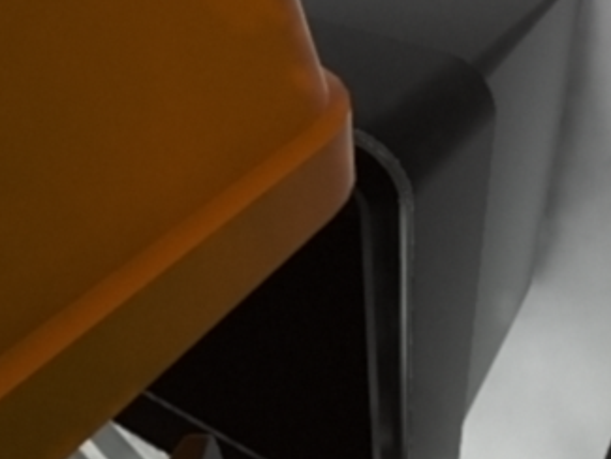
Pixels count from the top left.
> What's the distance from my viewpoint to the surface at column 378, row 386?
about 150mm
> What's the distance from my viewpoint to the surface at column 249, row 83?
about 80mm
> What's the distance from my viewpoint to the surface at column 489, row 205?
about 191mm
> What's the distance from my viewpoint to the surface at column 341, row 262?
about 334mm
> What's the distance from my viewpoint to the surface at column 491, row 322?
about 246mm
